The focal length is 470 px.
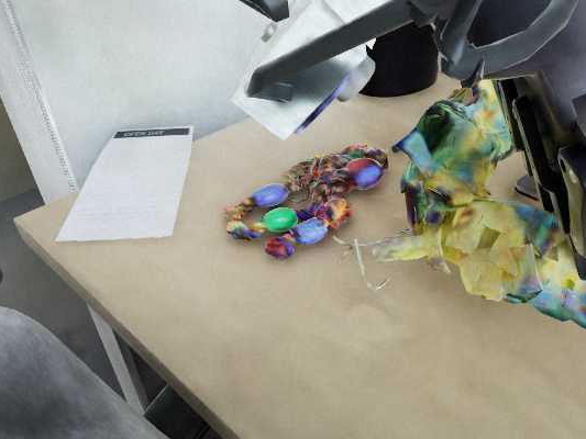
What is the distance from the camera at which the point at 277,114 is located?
0.141m

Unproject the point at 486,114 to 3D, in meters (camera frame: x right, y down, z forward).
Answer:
(0.139, -0.075, 0.332)

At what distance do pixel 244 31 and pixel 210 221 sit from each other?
0.343 m

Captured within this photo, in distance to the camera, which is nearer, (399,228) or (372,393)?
(372,393)

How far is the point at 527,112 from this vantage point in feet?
0.626

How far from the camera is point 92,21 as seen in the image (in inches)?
19.46

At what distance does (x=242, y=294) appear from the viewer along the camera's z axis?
33.8cm

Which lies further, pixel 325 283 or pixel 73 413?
pixel 325 283

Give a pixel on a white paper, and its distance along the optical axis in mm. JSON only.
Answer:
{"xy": [151, 187], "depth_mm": 452}

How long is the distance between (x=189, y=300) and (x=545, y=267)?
0.228 m

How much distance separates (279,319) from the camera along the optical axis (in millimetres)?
319

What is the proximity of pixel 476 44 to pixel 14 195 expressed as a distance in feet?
6.495

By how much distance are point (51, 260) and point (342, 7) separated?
34.3 centimetres

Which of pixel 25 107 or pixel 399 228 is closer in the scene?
pixel 399 228

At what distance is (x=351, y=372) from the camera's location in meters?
0.284

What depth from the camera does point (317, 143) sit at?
0.518m

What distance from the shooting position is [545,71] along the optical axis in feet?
0.533

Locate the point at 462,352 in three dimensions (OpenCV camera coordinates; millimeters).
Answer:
(107, 84, 292)
